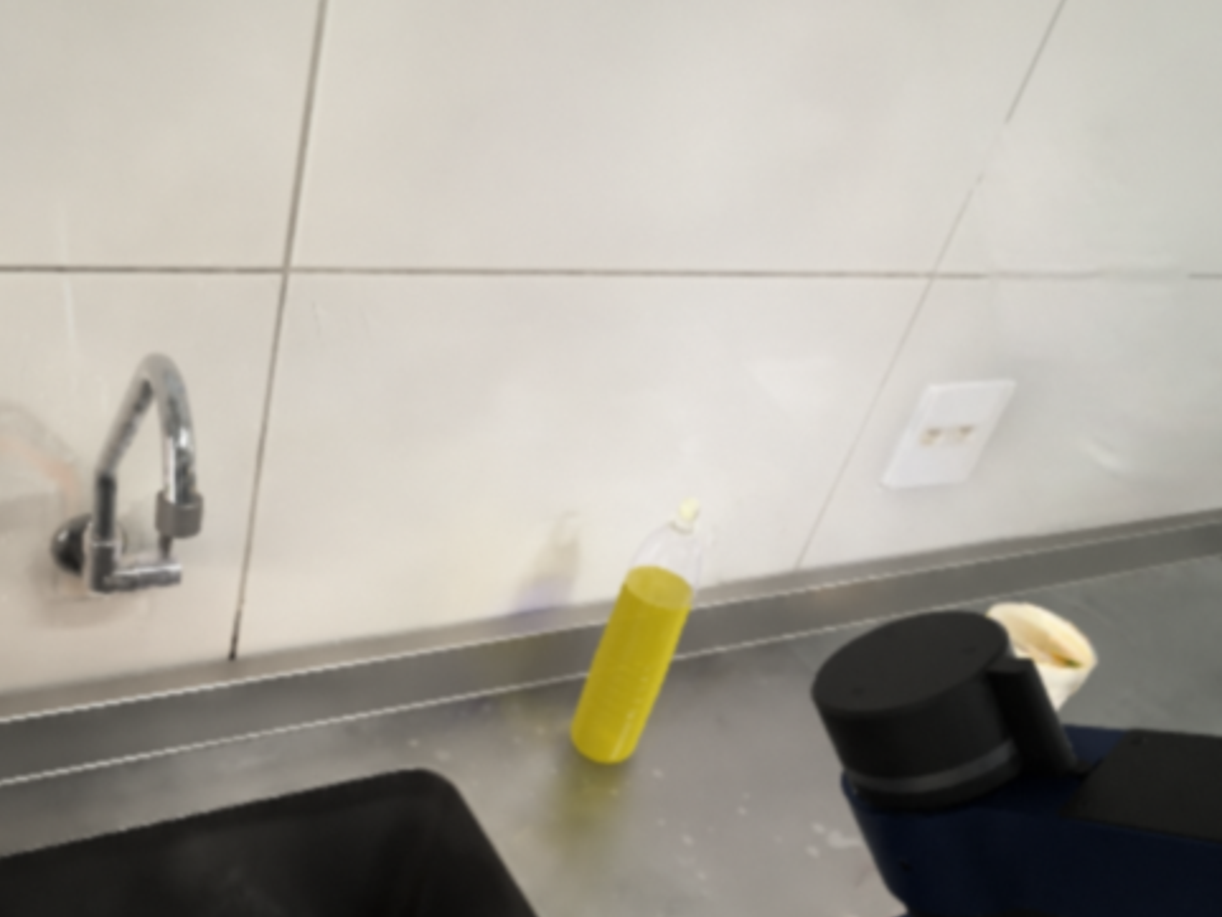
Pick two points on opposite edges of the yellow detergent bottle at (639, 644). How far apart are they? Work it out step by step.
Actual span ≈ 5.4 cm
Edge pixels: (604, 631), (670, 656)
Span in pixels = √((670 - 604)² + (656 - 631)²) = 71 px
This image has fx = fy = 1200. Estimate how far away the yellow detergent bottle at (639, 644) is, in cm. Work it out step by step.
Distance from the camera = focal length · actual span / span in pixels = 1200 · 5.4 / 71 = 91.3 cm
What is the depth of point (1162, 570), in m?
1.512
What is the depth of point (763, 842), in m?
0.968
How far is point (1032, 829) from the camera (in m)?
0.411
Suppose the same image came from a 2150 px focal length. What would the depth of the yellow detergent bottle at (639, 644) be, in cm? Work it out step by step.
Distance from the camera = focal length · actual span / span in pixels = 2150 · 5.4 / 71 = 163.5 cm
